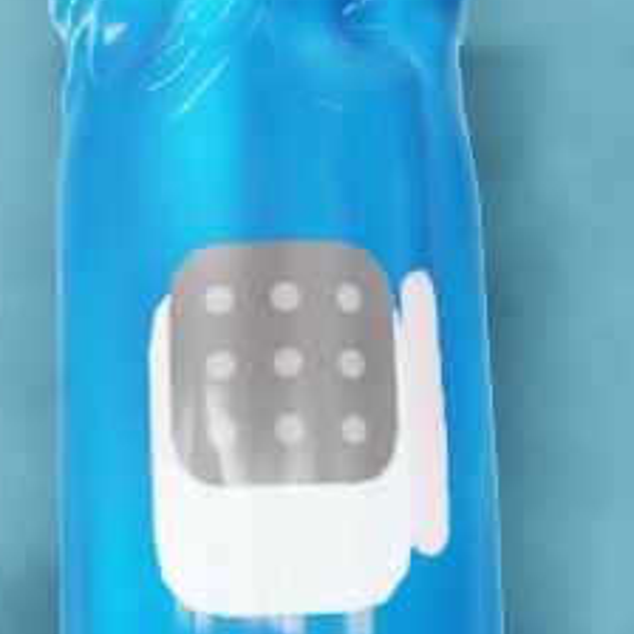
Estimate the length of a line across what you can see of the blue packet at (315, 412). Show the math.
Real size: about 4.1 cm
Endpoints: (59, 422), (492, 406)
Apparent size = sqrt((492 - 59)^2 + (422 - 406)^2) = 433 px
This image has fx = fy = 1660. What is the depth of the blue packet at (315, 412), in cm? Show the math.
Depth = focal length * real size / apparent size = 1660 * 4.1 / 433 = 15.7 cm
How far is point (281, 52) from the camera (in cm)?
15.2
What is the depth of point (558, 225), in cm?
19.4
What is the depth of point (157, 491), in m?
0.147
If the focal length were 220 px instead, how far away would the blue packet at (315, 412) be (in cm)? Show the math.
Depth = focal length * real size / apparent size = 220 * 4.1 / 433 = 2.1 cm
